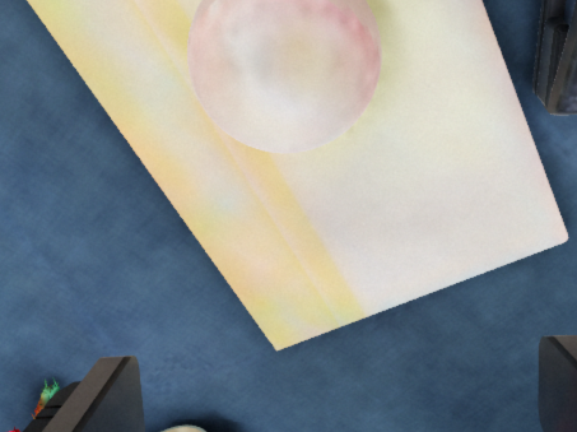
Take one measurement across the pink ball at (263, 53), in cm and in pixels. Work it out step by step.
True size ~ 6.0 cm
Opposite edges: (187, 53), (381, 53)
Size in the image = 381 - 187 = 194 px
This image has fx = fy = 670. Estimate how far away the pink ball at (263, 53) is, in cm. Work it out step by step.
Distance from the camera = focal length * true size / size in the image = 670 * 6.0 / 194 = 20.7 cm
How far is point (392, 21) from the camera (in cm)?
24.5
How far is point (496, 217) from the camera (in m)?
0.290
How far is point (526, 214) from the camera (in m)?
0.289
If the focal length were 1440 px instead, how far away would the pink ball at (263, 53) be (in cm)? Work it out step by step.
Distance from the camera = focal length * true size / size in the image = 1440 * 6.0 / 194 = 44.5 cm
